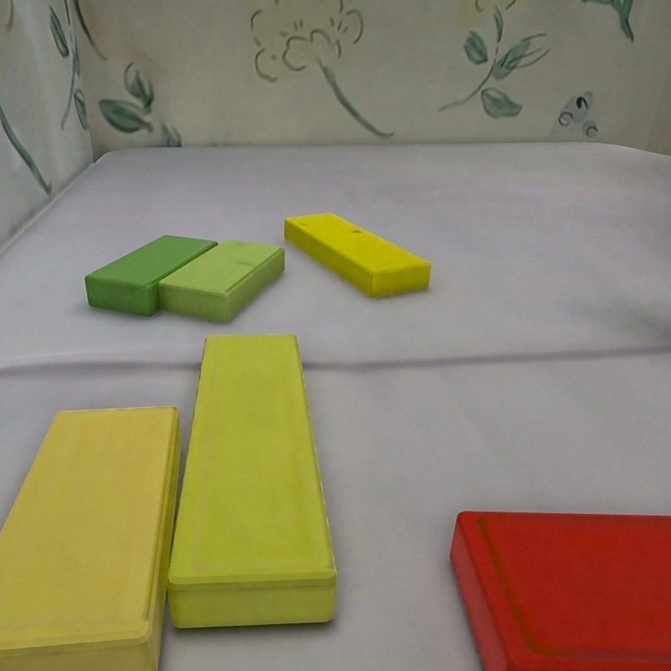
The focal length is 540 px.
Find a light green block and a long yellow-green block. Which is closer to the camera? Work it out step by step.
Light green block: at (194, 294), depth ≈ 20.4 cm
Long yellow-green block: at (286, 570), depth ≈ 9.2 cm
Compare the depths: 9.2 < 20.4
Closer to the camera: long yellow-green block
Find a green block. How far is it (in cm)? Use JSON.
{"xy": [119, 278], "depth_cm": 20.8}
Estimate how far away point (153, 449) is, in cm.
11.8
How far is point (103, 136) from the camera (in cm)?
60.4
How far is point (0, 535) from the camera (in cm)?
9.7
